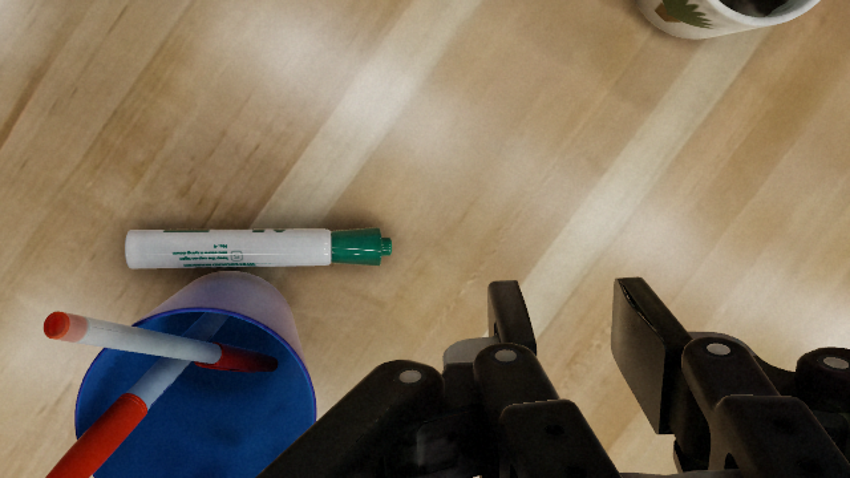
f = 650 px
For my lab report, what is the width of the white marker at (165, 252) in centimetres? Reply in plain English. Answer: The white marker at (165, 252) is approximately 1.7 cm in width.
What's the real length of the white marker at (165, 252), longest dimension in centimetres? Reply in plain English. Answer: The estimate for the length of the white marker at (165, 252) is 9.1 cm.
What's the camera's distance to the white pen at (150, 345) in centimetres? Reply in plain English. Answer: Measured from the camera, the white pen at (150, 345) is 21.8 cm away.
